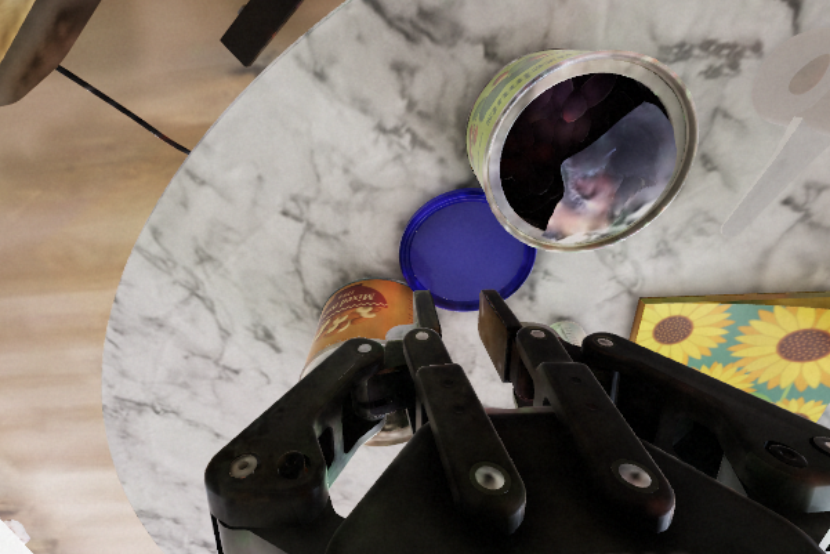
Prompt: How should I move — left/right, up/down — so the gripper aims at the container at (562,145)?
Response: Right by 0.06 m, up by 0.07 m.

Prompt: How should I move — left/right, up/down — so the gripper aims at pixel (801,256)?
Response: Right by 0.23 m, up by 0.00 m.

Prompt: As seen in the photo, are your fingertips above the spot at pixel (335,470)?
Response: Yes.

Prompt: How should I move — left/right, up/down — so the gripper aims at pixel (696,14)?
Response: Right by 0.12 m, up by 0.13 m.

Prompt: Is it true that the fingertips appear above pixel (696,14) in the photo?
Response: No.

